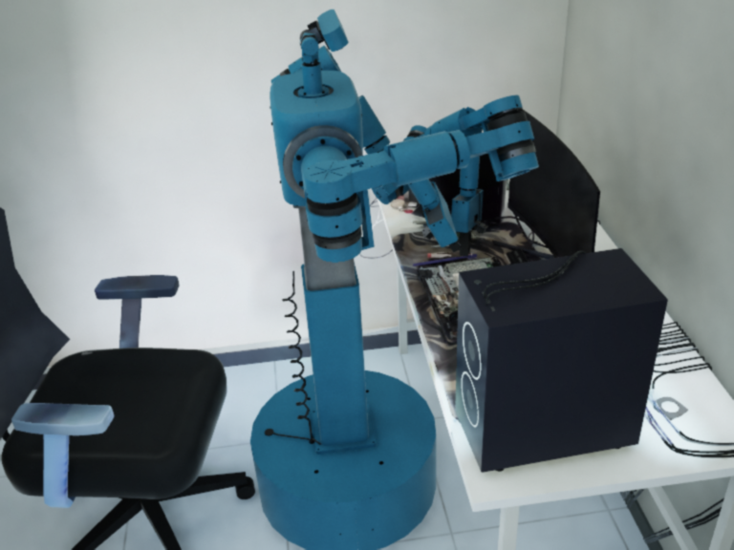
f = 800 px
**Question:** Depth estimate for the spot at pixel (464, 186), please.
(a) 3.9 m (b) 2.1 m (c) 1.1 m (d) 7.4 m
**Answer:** b

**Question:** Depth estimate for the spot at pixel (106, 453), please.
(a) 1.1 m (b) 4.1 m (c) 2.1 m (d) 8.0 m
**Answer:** c

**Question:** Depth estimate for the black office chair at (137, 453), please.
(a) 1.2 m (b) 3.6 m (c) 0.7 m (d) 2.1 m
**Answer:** d

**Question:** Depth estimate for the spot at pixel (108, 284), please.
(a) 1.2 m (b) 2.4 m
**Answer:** b

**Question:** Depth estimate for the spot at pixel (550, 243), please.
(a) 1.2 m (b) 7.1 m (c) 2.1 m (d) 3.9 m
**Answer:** c

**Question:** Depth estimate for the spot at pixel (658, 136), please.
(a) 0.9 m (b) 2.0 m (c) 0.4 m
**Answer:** b

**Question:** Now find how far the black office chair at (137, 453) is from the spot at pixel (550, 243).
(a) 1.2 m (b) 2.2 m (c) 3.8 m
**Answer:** a

